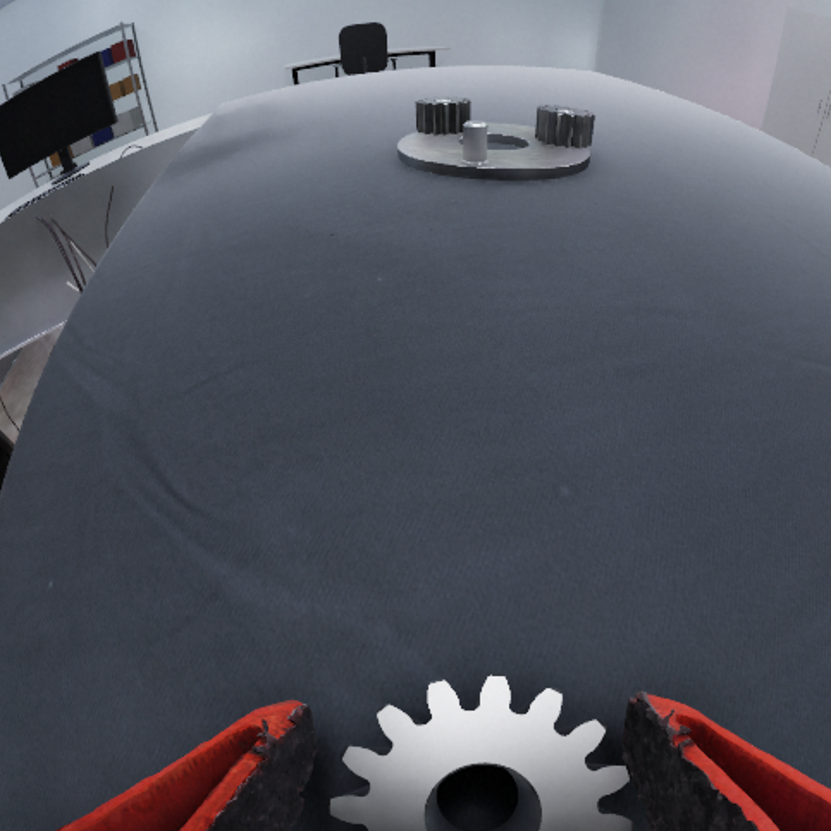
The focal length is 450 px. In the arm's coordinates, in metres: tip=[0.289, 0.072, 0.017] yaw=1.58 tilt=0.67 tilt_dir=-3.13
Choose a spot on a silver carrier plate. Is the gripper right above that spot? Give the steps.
Silver carrier plate: at (541, 160)
Going straight down, the gripper lands at: (464, 755)
Error right in the image ≈ 0.051 m
Error up in the image ≈ 0.291 m
Image right, in the arm's axes = (cos(yaw), sin(yaw)) = (cos(1.58), sin(1.58)) = (-0.009, 1.000)
Image up, in the arm's axes = (-sin(yaw), cos(yaw)) = (-1.000, -0.009)
Move = error right * image right + error up * image up = 0.051 * (-0.009, 1.000) + 0.291 * (-1.000, -0.009) = (-0.291, 0.048) m
New position = tip + move = (0.289, 0.072) + (-0.291, 0.048) = (-0.002, 0.120) m
Length of the move = sqrt((-0.291)^2 + 0.048^2) = 0.295 m
Lined up (within 0.02 m)? 0.295 >= 0.02, so no
